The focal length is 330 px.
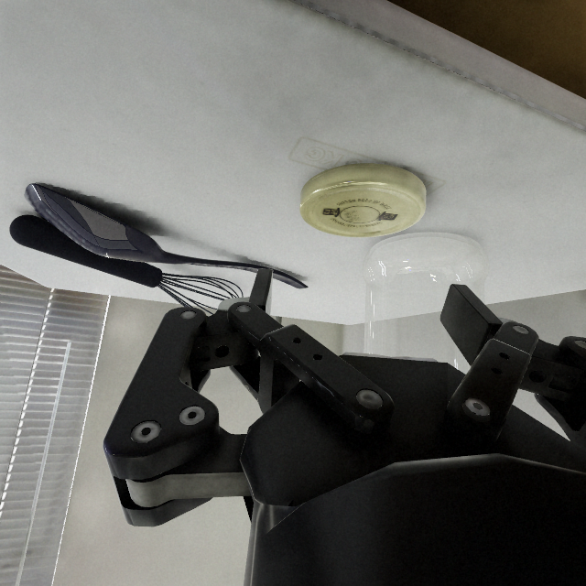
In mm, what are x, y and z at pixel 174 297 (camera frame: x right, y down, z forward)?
(-128, 4, 355)

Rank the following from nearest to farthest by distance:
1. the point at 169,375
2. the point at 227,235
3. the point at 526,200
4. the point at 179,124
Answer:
the point at 169,375 → the point at 179,124 → the point at 526,200 → the point at 227,235

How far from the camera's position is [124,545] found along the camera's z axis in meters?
0.874

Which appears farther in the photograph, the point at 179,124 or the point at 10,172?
the point at 10,172

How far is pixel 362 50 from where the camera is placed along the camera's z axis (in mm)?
97

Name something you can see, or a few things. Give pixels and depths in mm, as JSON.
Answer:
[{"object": "round jar lid", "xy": [340, 201], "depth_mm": 166}, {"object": "dark serving spoon", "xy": [90, 235], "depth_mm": 212}, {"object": "black whisk", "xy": [33, 233], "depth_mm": 236}]

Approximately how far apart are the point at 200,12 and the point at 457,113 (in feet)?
0.291

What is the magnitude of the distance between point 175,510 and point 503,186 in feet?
0.604

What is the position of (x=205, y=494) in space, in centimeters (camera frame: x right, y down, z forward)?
(-2.0, 4.6, 7.5)

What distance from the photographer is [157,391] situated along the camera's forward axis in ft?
0.264

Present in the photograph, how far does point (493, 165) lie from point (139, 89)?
14.6cm

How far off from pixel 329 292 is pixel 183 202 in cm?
25.6

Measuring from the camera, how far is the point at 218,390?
1018 mm

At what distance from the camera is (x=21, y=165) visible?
17.5cm

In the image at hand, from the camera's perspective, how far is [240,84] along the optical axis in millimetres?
112

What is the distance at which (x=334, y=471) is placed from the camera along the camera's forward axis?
0.221 ft

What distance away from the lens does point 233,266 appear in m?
0.304

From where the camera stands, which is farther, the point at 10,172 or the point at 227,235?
the point at 227,235
